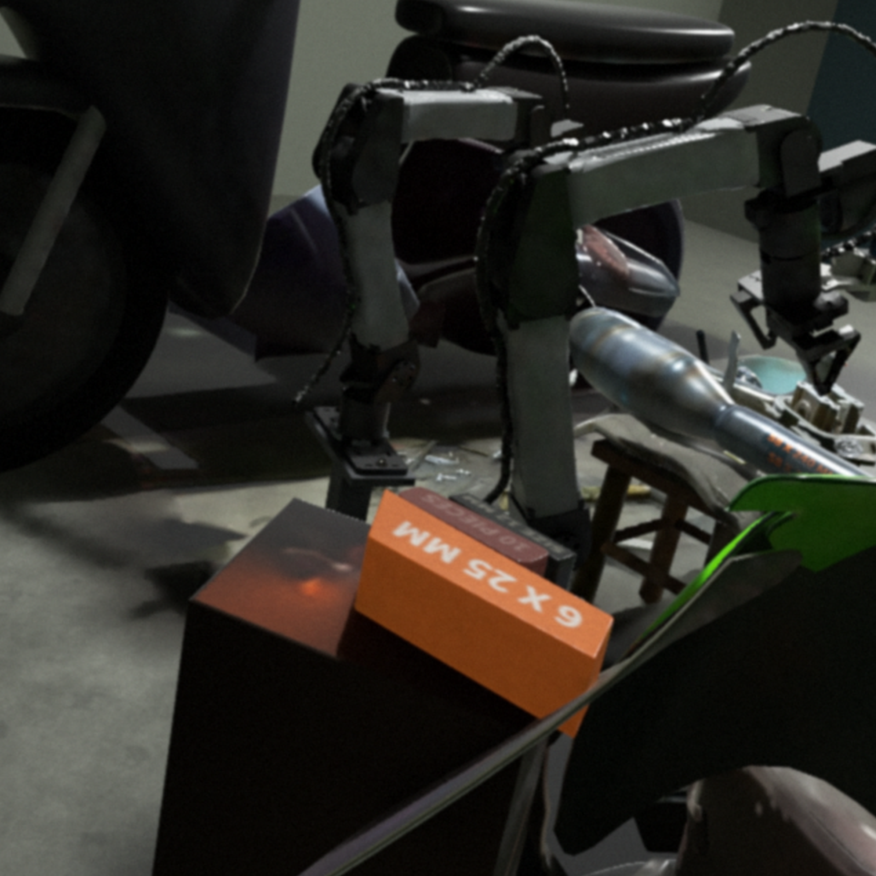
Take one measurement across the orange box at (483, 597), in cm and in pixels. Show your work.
Physical size ≈ 6.5 cm
Endpoints: (446, 663), (506, 558)
Size in the image = √((506 - 446)² + (663 - 558)²) = 121 px
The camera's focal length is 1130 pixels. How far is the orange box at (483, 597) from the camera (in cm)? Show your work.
Distance from the camera = focal length · physical size / size in the image = 1130 · 6.5 / 121 = 60.7 cm
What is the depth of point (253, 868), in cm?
62.4
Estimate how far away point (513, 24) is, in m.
1.784
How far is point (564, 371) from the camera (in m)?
1.003
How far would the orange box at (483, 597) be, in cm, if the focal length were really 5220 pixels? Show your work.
Distance from the camera = focal length · physical size / size in the image = 5220 · 6.5 / 121 = 280.4 cm
